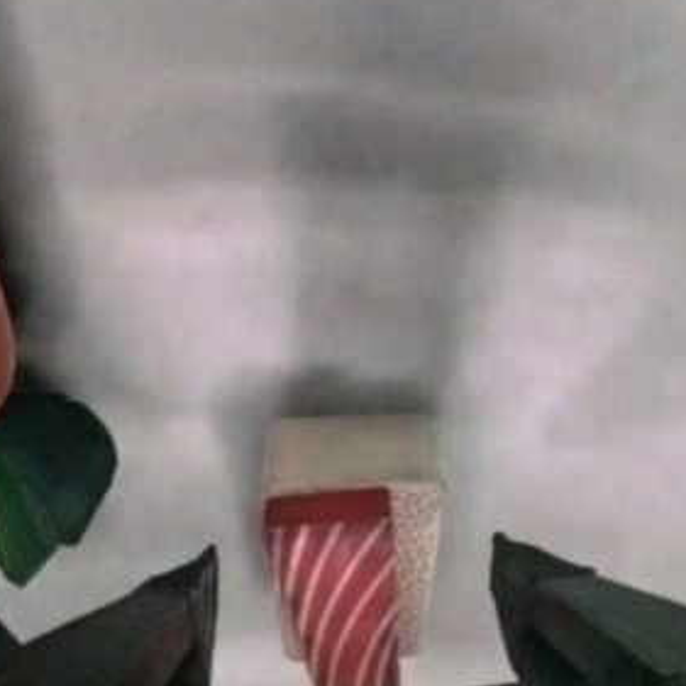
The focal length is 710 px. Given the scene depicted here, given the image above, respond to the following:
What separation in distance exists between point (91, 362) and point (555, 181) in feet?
0.340

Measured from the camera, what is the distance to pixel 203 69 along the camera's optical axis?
116mm

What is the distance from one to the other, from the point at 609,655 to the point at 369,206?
0.088 metres

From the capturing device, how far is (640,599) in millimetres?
99

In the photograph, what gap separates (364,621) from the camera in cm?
15.3

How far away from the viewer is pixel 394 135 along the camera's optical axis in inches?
4.88

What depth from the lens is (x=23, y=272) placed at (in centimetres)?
13.6

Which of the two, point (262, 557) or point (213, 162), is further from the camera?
point (262, 557)

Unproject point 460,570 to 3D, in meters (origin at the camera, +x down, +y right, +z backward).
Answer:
(0.065, 0.034, -0.195)

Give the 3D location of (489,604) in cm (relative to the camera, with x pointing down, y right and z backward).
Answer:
(8.1, 4.6, -20.6)

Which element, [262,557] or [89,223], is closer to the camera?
[89,223]

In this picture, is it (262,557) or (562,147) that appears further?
(262,557)

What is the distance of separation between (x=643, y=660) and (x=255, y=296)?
9.9 cm

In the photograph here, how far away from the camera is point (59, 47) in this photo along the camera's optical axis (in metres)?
0.111

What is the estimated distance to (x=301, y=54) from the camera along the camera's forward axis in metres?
0.115

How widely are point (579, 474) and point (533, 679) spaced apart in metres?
0.071

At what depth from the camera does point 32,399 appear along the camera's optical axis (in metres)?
0.144
